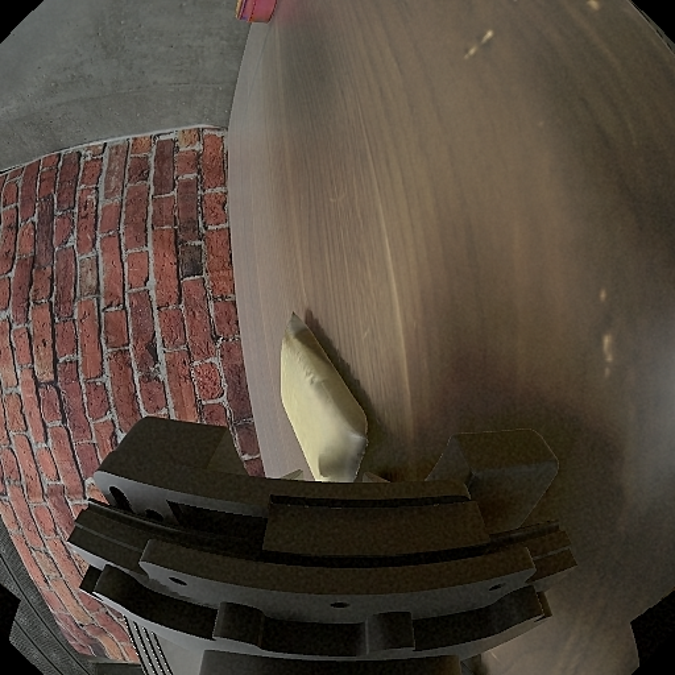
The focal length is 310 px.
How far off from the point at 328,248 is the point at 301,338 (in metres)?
0.06

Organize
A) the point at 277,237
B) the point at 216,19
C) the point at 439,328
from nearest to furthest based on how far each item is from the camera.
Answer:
1. the point at 439,328
2. the point at 277,237
3. the point at 216,19

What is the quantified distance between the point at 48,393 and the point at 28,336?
146 millimetres

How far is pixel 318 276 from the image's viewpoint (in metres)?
0.18

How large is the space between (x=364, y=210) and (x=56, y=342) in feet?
2.56

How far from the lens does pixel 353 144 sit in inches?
4.77

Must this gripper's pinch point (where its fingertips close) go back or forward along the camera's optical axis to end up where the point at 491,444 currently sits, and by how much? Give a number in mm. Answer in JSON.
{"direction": "back", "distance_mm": 104}

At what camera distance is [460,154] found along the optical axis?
2.79 inches

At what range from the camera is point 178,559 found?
1.01 inches

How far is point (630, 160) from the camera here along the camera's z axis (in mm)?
31

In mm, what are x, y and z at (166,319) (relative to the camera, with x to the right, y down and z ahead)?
(-393, -41, 635)

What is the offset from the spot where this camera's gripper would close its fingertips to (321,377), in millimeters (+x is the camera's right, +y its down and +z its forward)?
(-6, -53, 4)

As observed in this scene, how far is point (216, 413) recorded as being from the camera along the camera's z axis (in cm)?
66.6

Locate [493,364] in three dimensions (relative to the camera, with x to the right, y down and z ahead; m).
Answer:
(0.041, 0.007, 0.074)

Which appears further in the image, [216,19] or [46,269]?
[46,269]

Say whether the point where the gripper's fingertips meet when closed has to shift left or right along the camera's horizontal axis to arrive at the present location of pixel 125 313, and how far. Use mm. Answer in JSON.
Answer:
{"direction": "left", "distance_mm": 493}

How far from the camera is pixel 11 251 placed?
45.7cm

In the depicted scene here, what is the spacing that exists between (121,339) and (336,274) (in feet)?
2.17

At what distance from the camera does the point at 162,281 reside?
63.0cm

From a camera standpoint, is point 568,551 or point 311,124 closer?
point 568,551

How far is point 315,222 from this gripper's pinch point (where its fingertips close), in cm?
14.5

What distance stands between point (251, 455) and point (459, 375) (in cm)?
70.4

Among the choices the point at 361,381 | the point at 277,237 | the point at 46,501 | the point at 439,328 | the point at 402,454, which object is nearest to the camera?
the point at 439,328

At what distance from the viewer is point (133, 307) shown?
60.9cm

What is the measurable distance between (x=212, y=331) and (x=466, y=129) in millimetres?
682

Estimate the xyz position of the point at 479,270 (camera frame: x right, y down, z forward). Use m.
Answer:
(0.038, -0.018, 0.074)

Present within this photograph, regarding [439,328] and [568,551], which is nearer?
[568,551]
